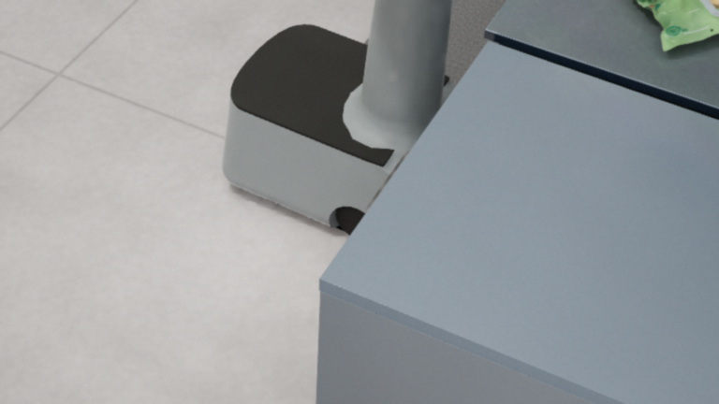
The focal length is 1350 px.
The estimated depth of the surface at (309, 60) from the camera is 3.13 m.
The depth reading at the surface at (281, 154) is 3.02 m.
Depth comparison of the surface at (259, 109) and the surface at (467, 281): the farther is the surface at (259, 109).
